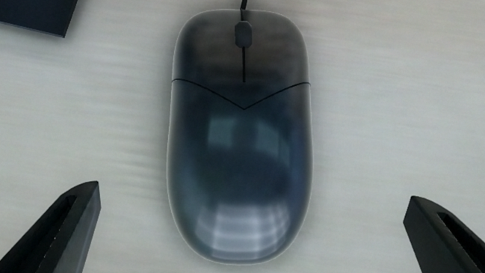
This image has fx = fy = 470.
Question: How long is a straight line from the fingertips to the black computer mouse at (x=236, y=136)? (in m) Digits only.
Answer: 0.034

